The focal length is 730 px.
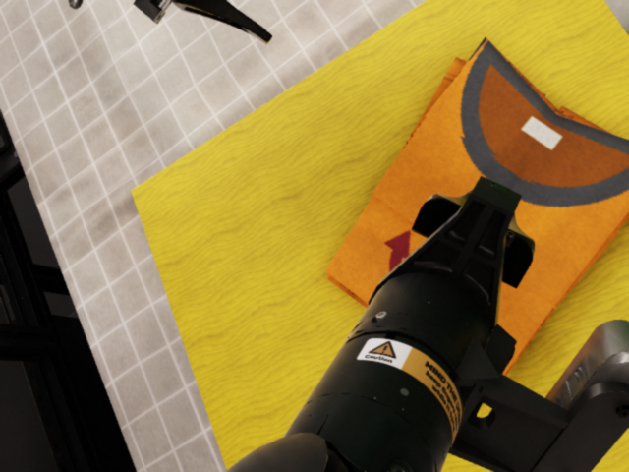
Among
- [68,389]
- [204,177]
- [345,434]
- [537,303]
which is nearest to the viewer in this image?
[345,434]

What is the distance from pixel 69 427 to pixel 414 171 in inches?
20.76

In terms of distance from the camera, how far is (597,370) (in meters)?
0.282

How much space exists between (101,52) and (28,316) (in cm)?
33.4

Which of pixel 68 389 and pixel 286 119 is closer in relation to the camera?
pixel 286 119

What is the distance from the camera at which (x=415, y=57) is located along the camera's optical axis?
23.64 inches

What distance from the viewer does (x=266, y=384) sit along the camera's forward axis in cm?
59.9

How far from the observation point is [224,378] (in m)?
0.616

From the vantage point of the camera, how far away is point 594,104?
1.755 ft

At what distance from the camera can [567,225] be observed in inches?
20.01

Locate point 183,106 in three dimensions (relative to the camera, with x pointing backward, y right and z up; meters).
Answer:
(-0.794, -0.143, 0.141)

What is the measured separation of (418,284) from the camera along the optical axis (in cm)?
32.0

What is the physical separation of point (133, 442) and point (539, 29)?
1.788 ft

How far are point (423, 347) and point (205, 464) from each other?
477mm

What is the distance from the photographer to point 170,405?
730 mm

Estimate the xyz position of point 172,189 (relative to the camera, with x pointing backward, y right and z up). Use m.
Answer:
(-0.675, -0.132, 0.043)

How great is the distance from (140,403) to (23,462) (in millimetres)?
208

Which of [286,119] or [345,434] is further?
[286,119]

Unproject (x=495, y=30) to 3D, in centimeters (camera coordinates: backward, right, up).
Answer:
(-57.6, 14.4, 16.3)

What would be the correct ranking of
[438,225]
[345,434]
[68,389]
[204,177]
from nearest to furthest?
[345,434] → [438,225] → [204,177] → [68,389]

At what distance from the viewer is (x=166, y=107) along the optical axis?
0.803 metres

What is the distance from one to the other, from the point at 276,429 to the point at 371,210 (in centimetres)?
19.3

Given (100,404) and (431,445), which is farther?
(100,404)
